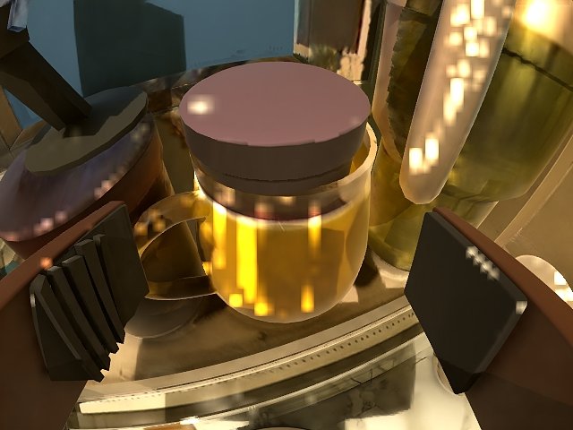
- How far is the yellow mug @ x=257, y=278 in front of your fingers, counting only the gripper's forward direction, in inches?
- 1.2 inches
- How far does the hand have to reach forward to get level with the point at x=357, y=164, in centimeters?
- 5.7 centimeters
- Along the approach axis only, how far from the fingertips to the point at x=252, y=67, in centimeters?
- 5.1 centimeters
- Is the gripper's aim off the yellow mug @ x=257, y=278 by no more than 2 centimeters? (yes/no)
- No
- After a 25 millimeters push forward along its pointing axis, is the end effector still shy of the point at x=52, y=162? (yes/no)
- No
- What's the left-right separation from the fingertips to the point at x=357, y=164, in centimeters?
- Right 3.4 centimeters
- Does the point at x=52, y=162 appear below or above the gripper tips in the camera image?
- Above
